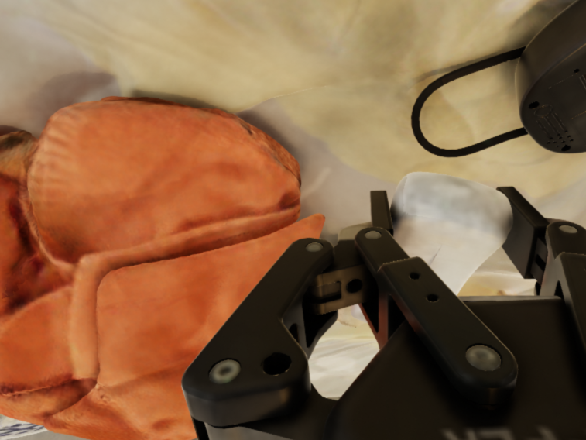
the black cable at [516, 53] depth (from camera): 0.198 m
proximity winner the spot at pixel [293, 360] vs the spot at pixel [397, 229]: the spot at pixel [293, 360]
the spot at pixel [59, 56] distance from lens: 0.218 m
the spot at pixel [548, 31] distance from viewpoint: 0.176 m
